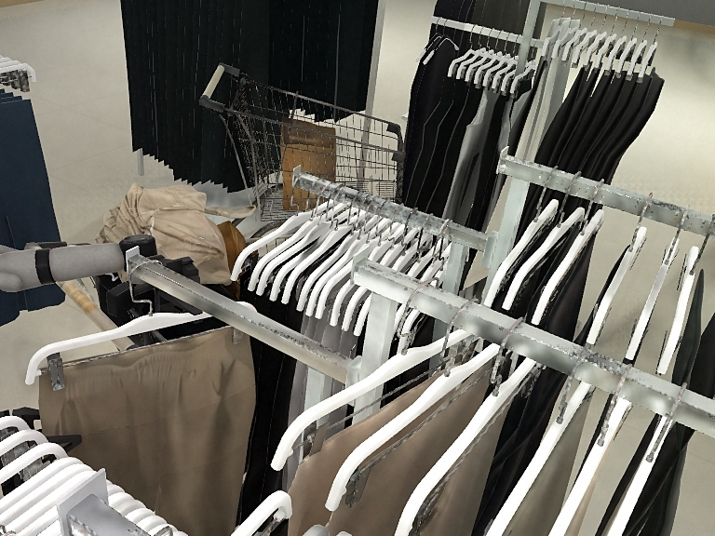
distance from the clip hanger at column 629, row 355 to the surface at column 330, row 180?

204.4 centimeters

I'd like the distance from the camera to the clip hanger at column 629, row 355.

93.3 centimeters

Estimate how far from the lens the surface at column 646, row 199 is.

101.7 centimeters

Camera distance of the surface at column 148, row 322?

103.7 centimeters

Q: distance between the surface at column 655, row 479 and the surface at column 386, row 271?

55.6 centimeters

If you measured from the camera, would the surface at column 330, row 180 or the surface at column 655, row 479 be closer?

the surface at column 655, row 479

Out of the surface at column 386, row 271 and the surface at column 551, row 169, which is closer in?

the surface at column 386, row 271

